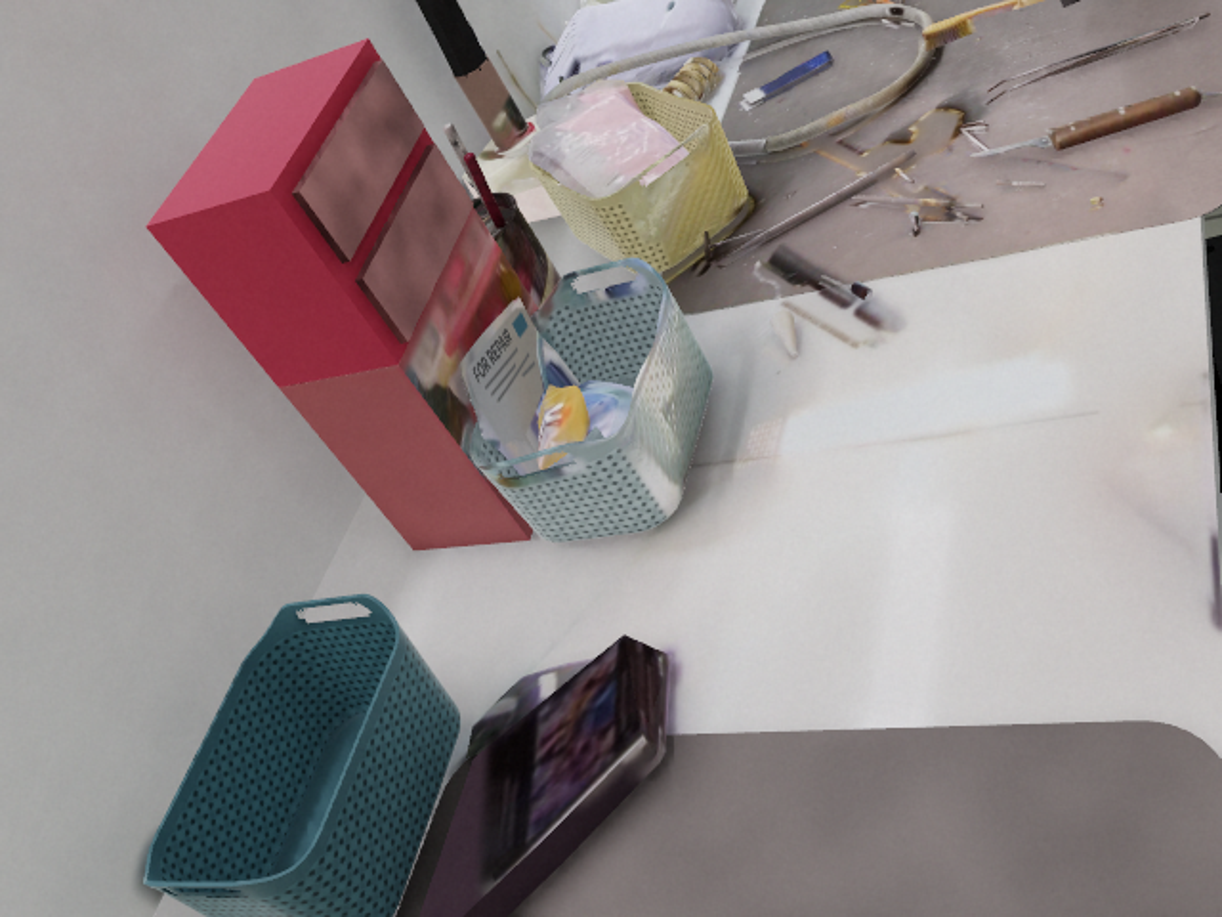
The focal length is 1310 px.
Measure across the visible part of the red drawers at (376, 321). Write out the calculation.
True size ~ 16.7 cm
Edge pixels: (286, 396), (488, 229)
Size in pixels = sqrt((488 - 286)**2 + (396 - 229)**2) = 262 px
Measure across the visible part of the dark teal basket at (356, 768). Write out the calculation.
True size ~ 13.0 cm
Edge pixels: (214, 718), (427, 825)
Size in pixels = sqrt((427 - 214)**2 + (825 - 718)**2) = 238 px
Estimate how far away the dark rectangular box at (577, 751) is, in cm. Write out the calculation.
True size ~ 17.2 cm
Edge pixels: (422, 907), (672, 657)
Size in pixels = sqrt((672 - 422)**2 + (907 - 657)**2) = 354 px
Distance from the camera = focal length * true size / size in pixels = 1310 * 17.2 / 354 = 63.6 cm
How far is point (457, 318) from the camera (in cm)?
78.0
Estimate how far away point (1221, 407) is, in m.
1.60
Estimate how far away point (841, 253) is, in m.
0.87
